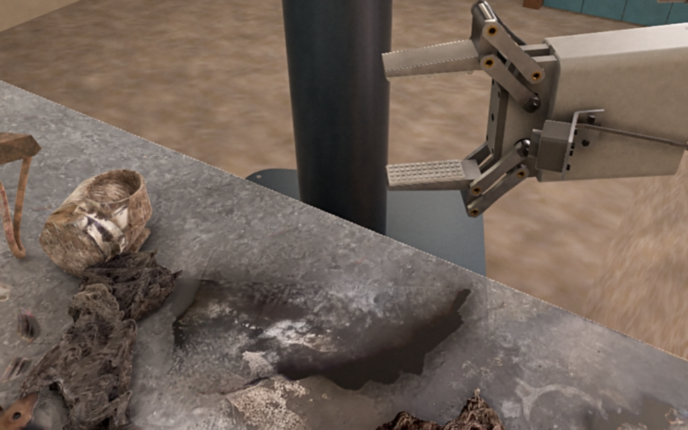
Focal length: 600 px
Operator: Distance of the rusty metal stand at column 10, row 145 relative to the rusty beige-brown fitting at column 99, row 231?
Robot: It's about 13.2 centimetres.
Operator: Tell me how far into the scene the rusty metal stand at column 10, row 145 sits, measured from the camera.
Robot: The rusty metal stand at column 10, row 145 sits about 66.0 centimetres away.
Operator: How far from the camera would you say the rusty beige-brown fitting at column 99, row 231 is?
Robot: I'd estimate 68.3 centimetres.
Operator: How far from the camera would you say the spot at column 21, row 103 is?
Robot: It's 106.5 centimetres away.
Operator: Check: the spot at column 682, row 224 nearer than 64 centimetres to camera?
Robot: no
